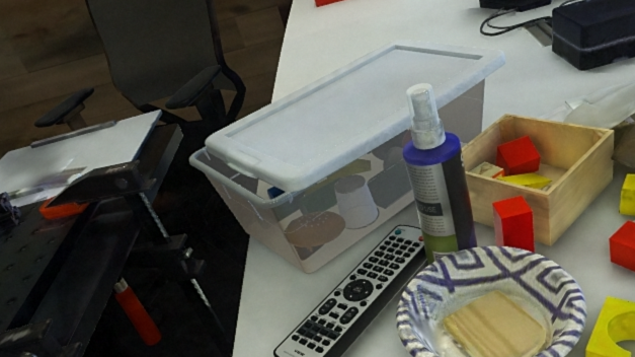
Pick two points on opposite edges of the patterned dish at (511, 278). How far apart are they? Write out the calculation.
Real span ≈ 14.9 cm
Edges: (396, 314), (587, 314)
Span in the image = 587 - 396 = 191 px
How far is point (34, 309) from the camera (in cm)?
39.7
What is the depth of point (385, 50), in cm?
75.7
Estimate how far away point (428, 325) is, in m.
0.475
